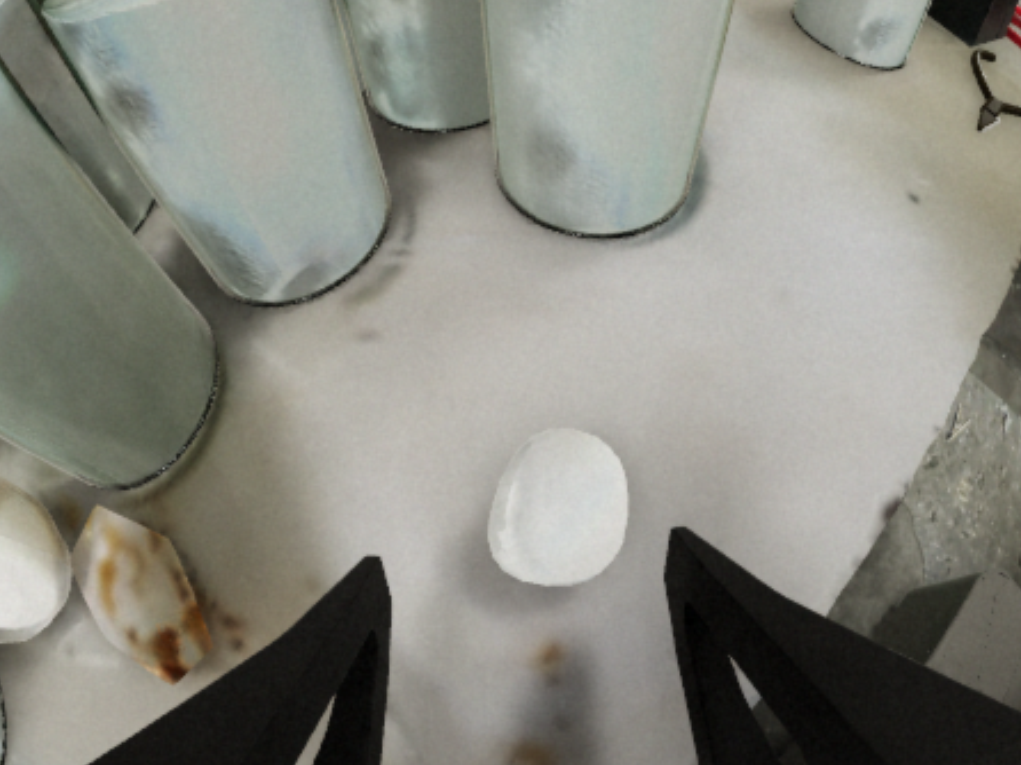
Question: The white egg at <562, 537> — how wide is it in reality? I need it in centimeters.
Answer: 3.0 cm

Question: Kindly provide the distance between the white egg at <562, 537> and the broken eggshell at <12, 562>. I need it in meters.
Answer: 0.141 m

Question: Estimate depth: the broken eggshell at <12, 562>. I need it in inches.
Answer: 4.3 in

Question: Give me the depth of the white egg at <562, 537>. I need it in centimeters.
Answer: 12.3 cm

